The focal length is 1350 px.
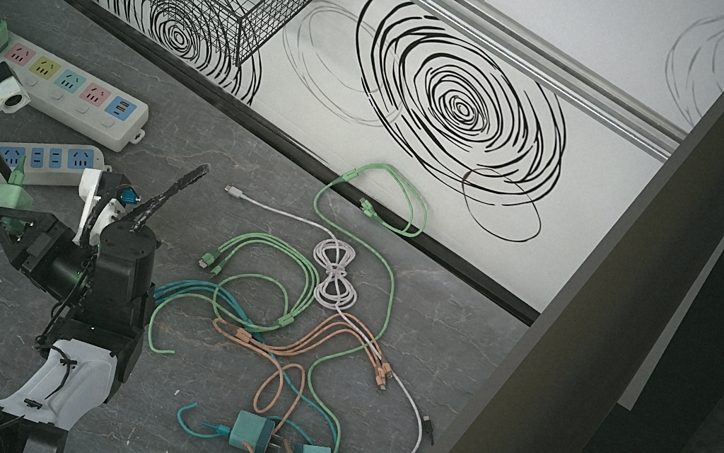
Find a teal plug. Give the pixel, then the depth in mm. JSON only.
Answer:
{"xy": [252, 427], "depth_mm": 1632}

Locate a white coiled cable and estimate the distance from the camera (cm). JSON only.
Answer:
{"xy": [334, 272], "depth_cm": 179.3}

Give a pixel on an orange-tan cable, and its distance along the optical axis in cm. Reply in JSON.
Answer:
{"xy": [238, 333], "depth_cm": 170.6}

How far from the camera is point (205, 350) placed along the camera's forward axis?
1.715m

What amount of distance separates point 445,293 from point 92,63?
615 millimetres

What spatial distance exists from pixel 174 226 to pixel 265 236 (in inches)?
4.84

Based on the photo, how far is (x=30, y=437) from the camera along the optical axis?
1128mm

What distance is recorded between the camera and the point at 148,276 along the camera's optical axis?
1370 millimetres

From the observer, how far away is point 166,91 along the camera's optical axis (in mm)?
1948

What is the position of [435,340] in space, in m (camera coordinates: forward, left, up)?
(1.773, -0.096, -0.150)

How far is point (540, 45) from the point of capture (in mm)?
1516

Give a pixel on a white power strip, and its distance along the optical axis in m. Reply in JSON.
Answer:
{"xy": [54, 89], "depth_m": 1.880}

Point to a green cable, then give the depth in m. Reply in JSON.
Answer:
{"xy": [367, 207], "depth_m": 1.874}

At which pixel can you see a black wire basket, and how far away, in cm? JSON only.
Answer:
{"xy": [278, 29], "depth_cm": 163.9}

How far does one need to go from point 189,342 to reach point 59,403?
0.522 meters

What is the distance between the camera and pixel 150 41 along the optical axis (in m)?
2.024

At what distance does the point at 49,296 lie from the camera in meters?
1.726

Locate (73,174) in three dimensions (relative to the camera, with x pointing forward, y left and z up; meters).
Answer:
(1.808, 0.385, 0.070)

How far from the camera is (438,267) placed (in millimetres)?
1842

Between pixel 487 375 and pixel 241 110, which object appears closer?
pixel 487 375

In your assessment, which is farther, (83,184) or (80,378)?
(83,184)

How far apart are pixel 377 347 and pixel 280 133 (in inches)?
15.38

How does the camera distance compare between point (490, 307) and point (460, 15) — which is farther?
point (490, 307)
